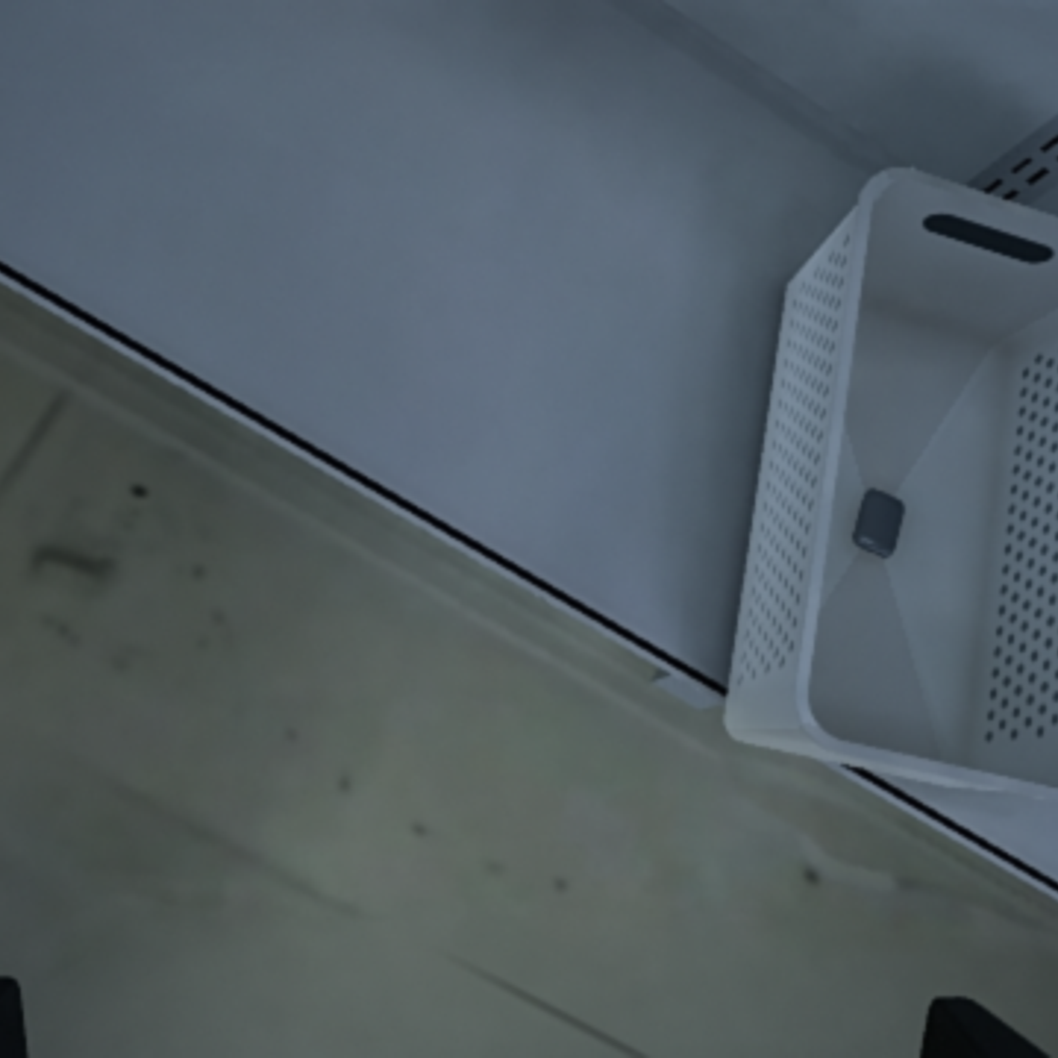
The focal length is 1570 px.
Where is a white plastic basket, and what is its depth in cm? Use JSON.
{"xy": [918, 662], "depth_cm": 73.9}
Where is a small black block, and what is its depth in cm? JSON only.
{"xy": [880, 506], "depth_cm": 74.0}
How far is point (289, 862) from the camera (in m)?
0.745
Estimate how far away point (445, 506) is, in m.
0.685
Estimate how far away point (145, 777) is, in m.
0.732
